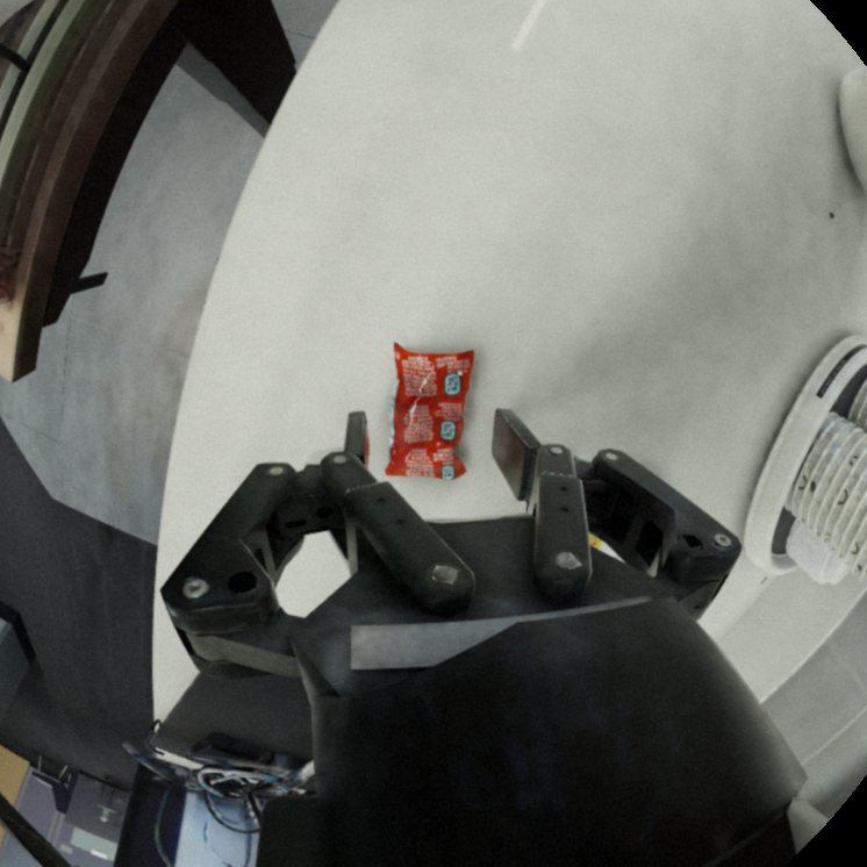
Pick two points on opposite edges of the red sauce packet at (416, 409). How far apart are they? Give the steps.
Actual size ≈ 3.4 cm
Edge pixels: (388, 408), (463, 413)
Size in the image = √((463 − 388)² + (413 − 408)²) = 75 px
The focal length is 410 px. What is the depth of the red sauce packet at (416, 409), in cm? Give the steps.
Distance = focal length × actual size / size in the image = 410 × 3.4 / 75 = 18.6 cm
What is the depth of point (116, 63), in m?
0.141
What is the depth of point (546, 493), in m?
0.095
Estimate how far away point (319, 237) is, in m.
0.156
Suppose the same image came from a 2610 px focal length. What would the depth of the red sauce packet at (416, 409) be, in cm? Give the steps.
Distance = focal length × actual size / size in the image = 2610 × 3.4 / 75 = 118.3 cm
